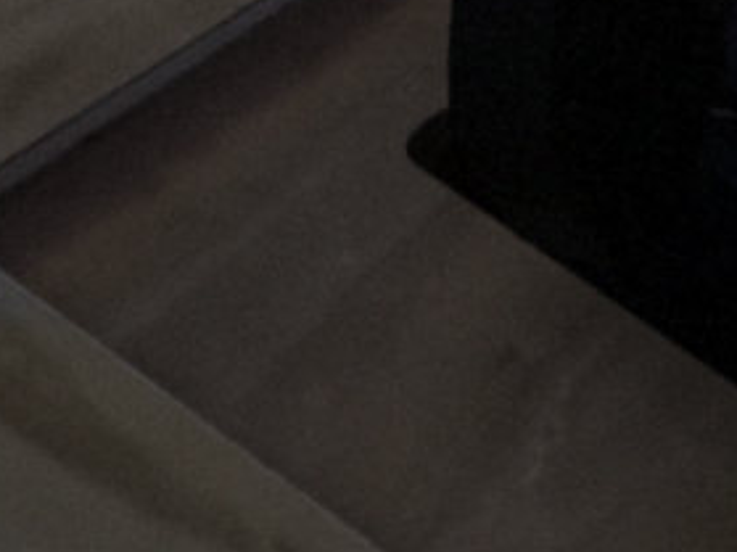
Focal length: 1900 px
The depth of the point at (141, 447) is 40.0 cm.
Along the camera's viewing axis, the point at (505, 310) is 46.2 cm out.
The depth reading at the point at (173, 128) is 48.2 cm.
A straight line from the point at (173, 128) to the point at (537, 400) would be 11.6 cm long.
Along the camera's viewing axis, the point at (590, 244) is 40.8 cm out.
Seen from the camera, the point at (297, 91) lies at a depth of 49.9 cm.
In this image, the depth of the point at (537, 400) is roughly 44.5 cm.
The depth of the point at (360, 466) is 42.4 cm.
